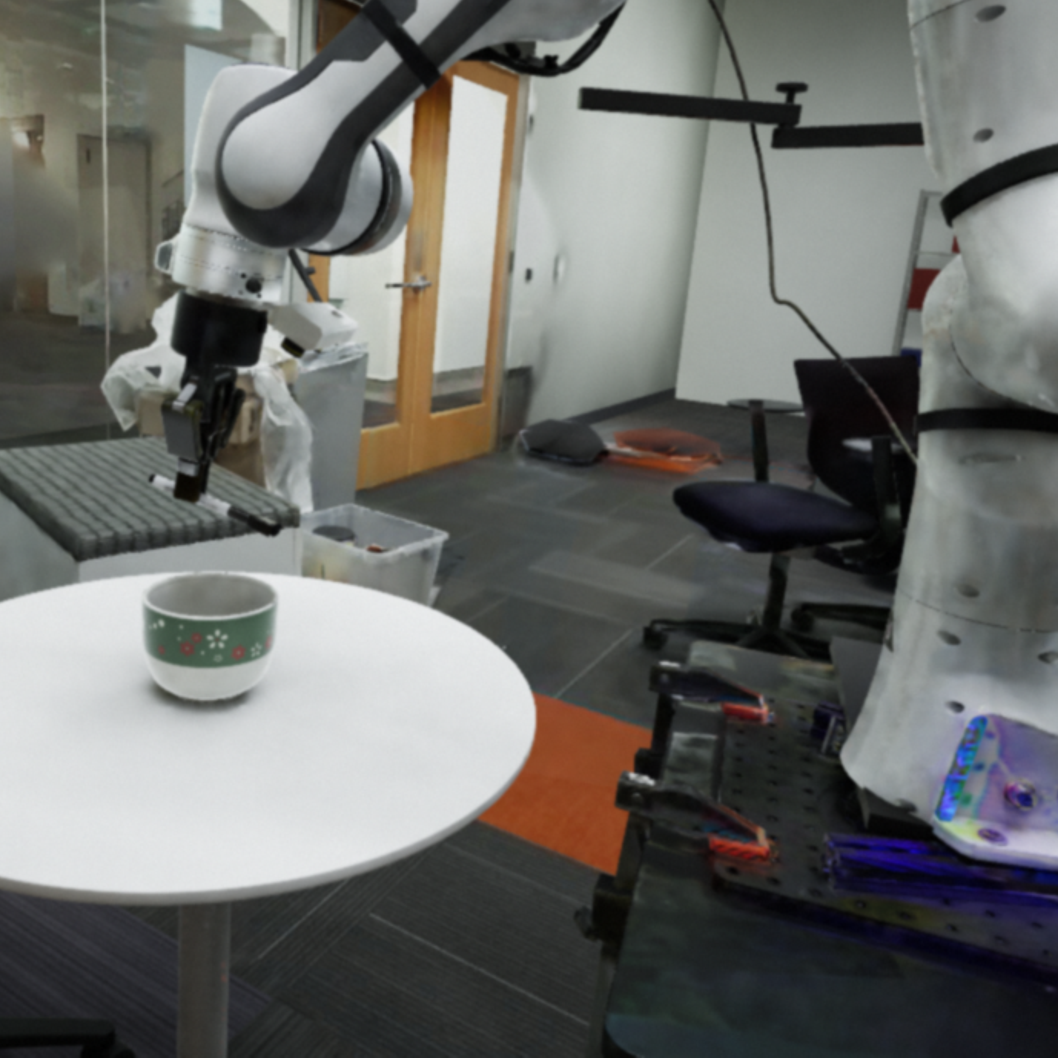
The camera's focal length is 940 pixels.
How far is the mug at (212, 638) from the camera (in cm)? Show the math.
Actual span ≈ 11.4 cm
Edge pixels: (142, 638), (276, 638)
Span in pixels = 276 - 142 = 134 px
Depth = focal length × actual span / span in pixels = 940 × 11.4 / 134 = 80.0 cm
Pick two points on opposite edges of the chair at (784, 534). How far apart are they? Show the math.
Actual span ≈ 87.1 cm
Edge pixels: (759, 647), (824, 359)
Span in pixels = √((824 - 759)² + (647 - 359)²) = 295 px
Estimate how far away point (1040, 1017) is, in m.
0.520
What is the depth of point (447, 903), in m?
1.680
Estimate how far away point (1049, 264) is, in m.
0.506
